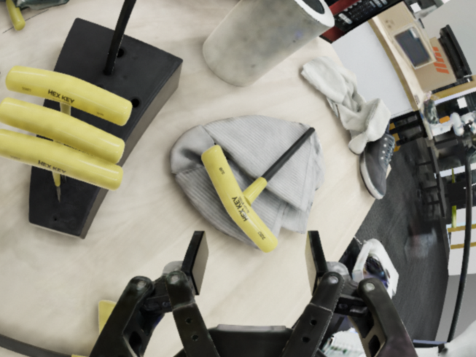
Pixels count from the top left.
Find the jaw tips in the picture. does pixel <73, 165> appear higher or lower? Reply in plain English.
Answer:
Pixel <73, 165> is higher in the picture.
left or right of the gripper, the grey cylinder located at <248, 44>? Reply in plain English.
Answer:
Left, no doubt.
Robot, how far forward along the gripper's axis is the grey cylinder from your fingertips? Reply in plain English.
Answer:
About 0.174 meters.
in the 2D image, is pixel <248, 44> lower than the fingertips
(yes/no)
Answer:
No.
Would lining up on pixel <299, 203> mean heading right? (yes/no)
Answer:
Yes.
